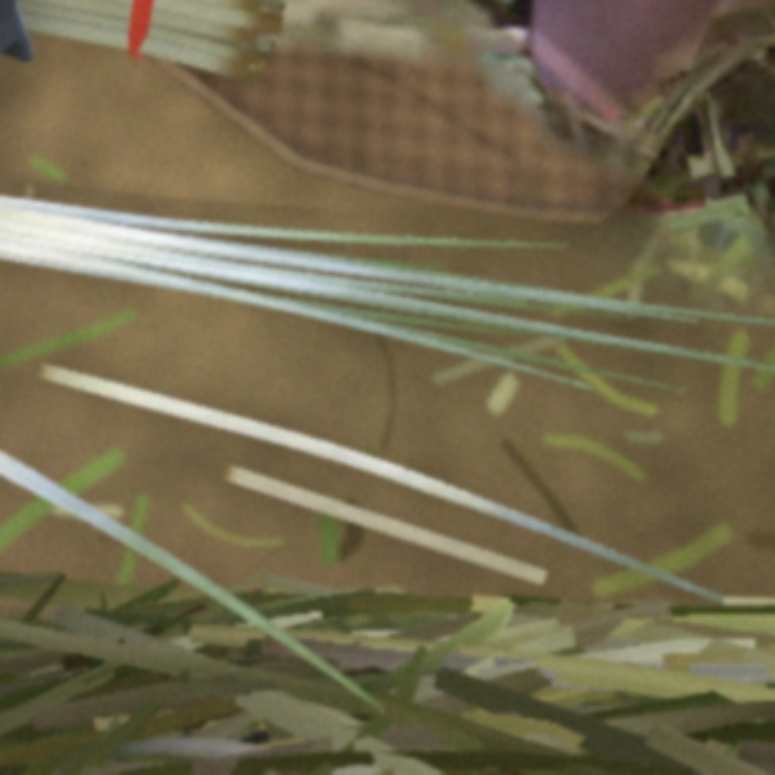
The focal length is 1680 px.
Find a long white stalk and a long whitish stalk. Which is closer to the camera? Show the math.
Long white stalk: pixel (285, 491), depth ≈ 49.5 cm
Long whitish stalk: pixel (90, 513), depth ≈ 36.2 cm
Comparison: 36.2 < 49.5
Closer to the camera: long whitish stalk
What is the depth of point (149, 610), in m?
0.43
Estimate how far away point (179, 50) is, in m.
0.51
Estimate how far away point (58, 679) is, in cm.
40.4
